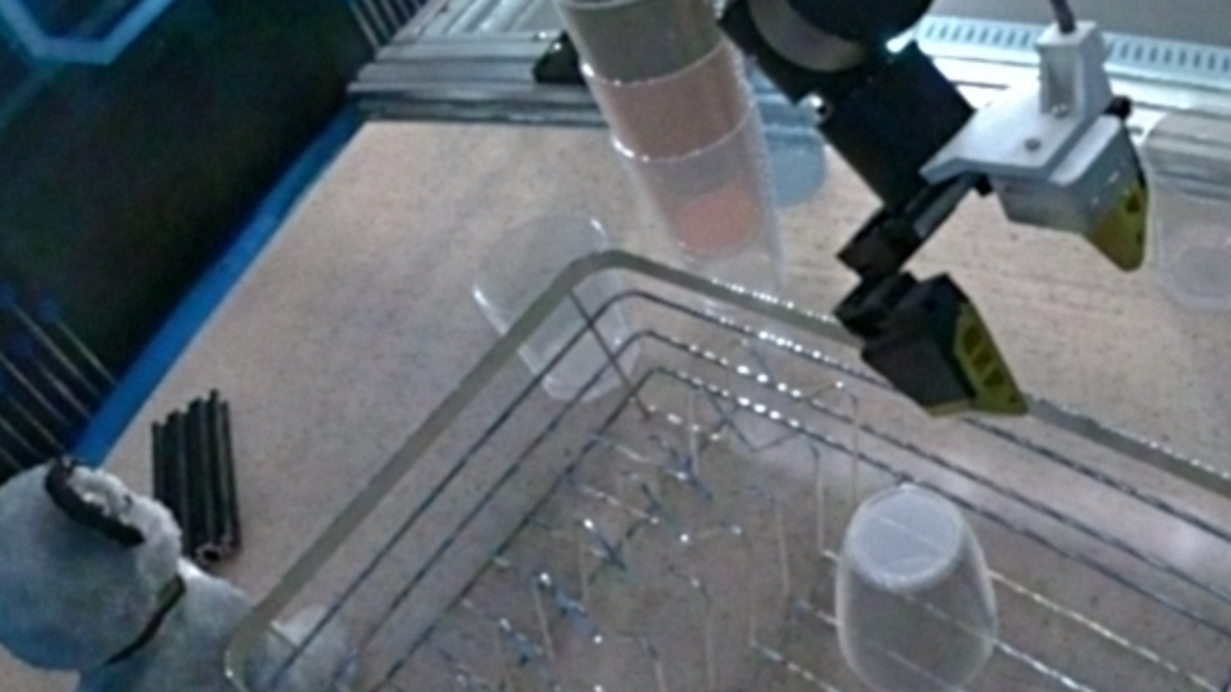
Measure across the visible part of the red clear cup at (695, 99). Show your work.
True size ~ 7.9 cm
Edge pixels: (601, 112), (748, 92)
Apparent size = sqrt((748 - 601)**2 + (112 - 92)**2) = 148 px
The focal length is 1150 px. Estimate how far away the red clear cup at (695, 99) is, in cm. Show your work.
Depth = focal length * true size / apparent size = 1150 * 7.9 / 148 = 61.4 cm
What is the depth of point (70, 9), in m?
0.792
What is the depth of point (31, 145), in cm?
80.0
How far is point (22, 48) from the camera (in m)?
0.769
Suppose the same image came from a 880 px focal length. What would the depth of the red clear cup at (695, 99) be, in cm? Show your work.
Depth = focal length * true size / apparent size = 880 * 7.9 / 148 = 47.0 cm
